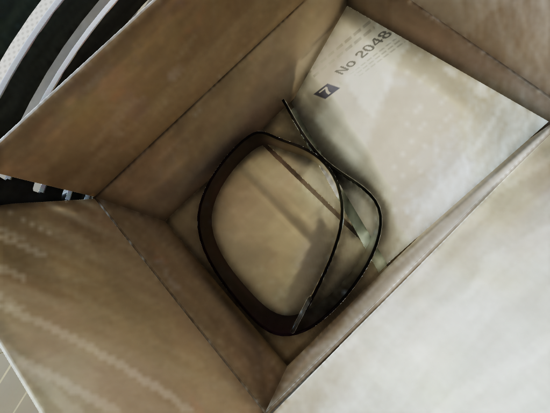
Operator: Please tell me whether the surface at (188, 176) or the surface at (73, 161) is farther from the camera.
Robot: surface at (188, 176)
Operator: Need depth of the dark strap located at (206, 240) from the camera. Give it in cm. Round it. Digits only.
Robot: 37
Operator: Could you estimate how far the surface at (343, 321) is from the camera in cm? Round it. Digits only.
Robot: 29
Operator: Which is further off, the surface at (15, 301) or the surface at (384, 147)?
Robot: surface at (384, 147)
